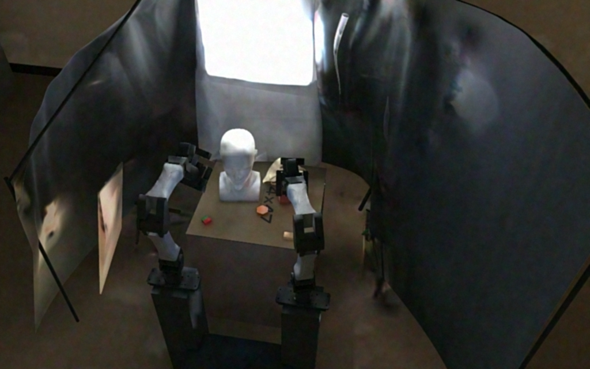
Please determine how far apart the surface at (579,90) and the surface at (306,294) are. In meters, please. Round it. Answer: The distance is about 1.1 meters.
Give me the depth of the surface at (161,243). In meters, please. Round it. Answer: It's roughly 1.7 meters from the lens.
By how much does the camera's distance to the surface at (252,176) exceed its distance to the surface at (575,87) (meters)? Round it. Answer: Close to 0.9 meters.
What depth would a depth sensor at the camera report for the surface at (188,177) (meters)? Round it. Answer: 1.9 meters, roughly.
